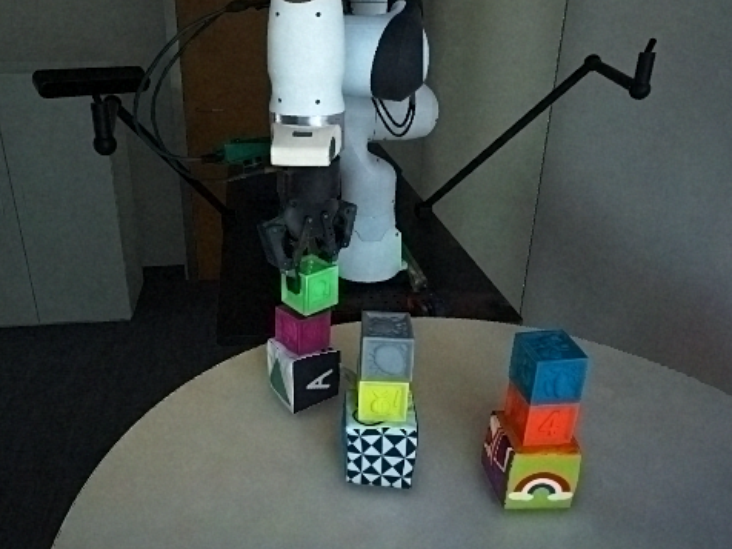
> depth from camera for the blue block at 546,379
63.7 cm.
> What depth would a depth sensor at the camera report for the green block at 326,283?
79.3 cm.
> Estimate the camera's range to the yellow block at 377,406.
68.2 cm.
